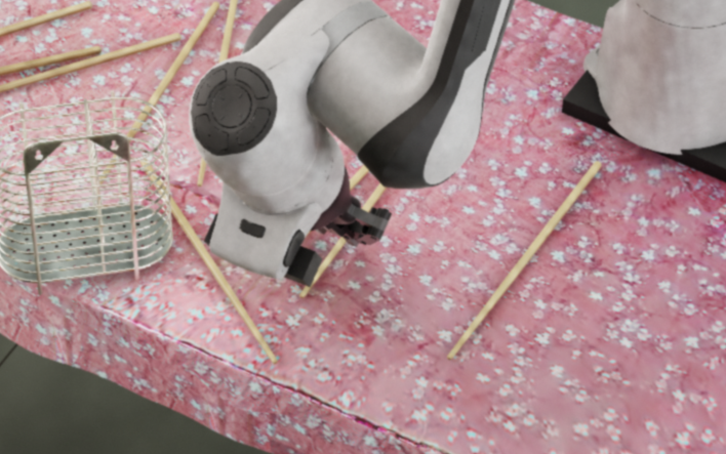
From where the picture was taken, the surface at (642, 49) is about 7.2 feet away.
From where the picture was taken, the wooden chopstick near (86, 6) is about 7.8 feet away.
From where the picture was taken, the silver wire utensil holder near (117, 218) is about 7.2 feet away.
